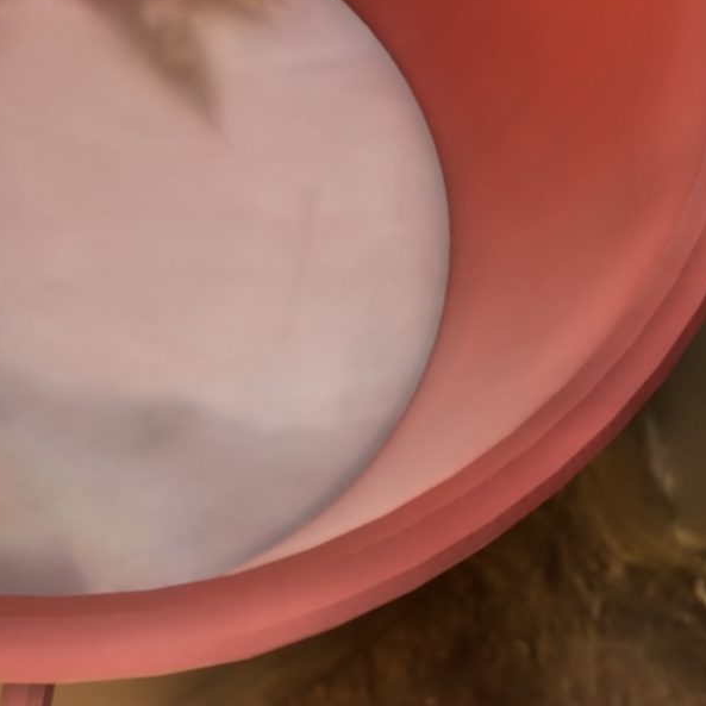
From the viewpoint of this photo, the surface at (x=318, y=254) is 75.4 cm away.
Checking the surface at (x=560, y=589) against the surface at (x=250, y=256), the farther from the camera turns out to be the surface at (x=560, y=589).
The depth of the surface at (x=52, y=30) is 77.0 cm.
